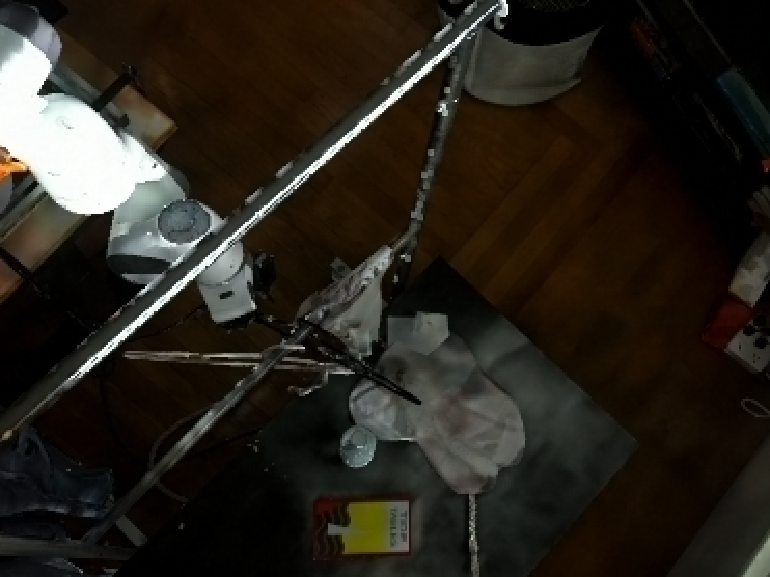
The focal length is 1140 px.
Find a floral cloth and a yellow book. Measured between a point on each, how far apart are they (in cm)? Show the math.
Floral cloth: at (358, 316), depth: about 198.5 cm
Yellow book: at (345, 519), depth: about 212.4 cm
Gap in the image plane: about 39.4 cm
Depth gap = 212.4 - 198.5 = 13.9 cm
Total distance = sqrt(gap in the image plane^2 + depth gap^2) = sqrt(39.4^2 + 13.9^2) = 41.8 cm
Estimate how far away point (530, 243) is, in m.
2.853
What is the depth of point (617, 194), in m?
2.937
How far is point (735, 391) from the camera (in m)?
2.834
